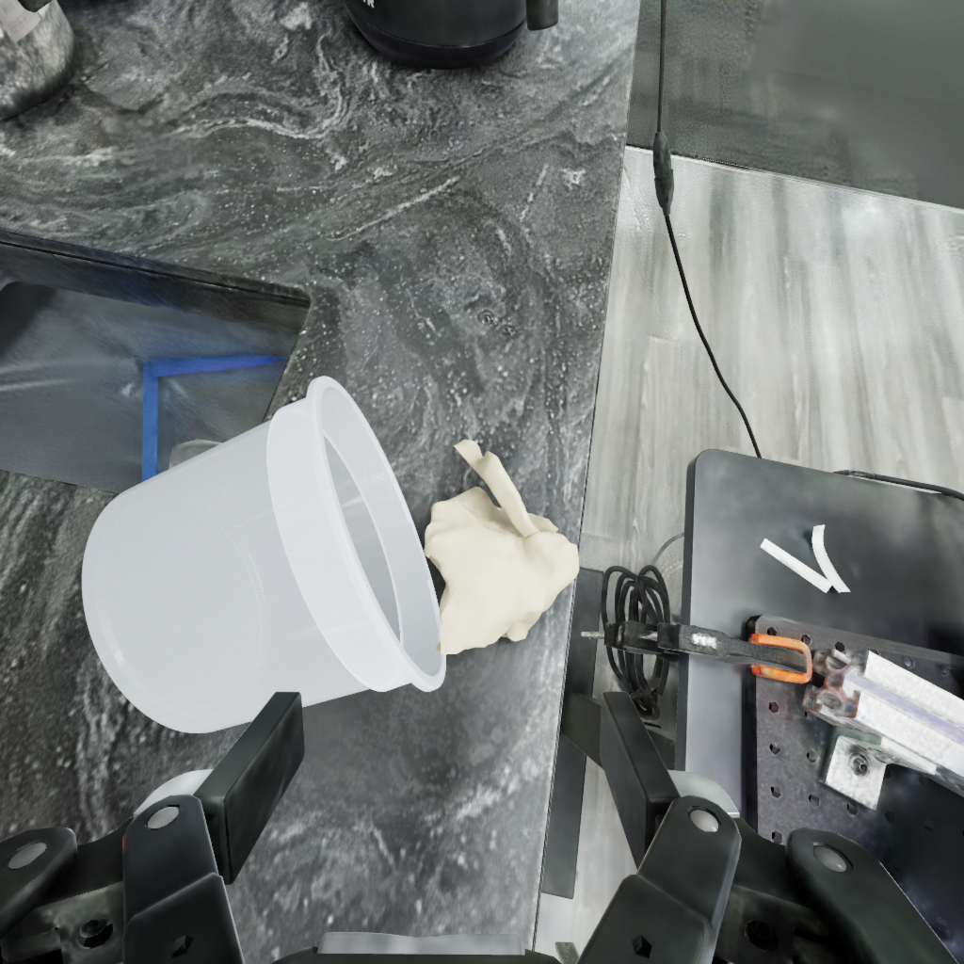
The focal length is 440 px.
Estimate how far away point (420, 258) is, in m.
0.283
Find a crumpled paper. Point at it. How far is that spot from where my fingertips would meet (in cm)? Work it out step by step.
Where the fingertips would meet: at (454, 697), depth ≈ 13.9 cm
Crumpled paper: at (498, 563), depth ≈ 18.0 cm
Ahead = object depth - fingertip depth = 18.0 - 13.9 = 4.1 cm
Right of the fingertips ≈ 1.5 cm
Down from the fingertips ≈ -3.5 cm
Distance = √(ahead² + right² + down²) = √(4.1² + 1.5² + (-3.5)²) = 5.6 cm
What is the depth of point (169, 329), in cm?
42.0
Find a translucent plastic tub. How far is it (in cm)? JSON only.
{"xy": [220, 552], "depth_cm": 11.5}
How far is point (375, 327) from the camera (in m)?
0.263
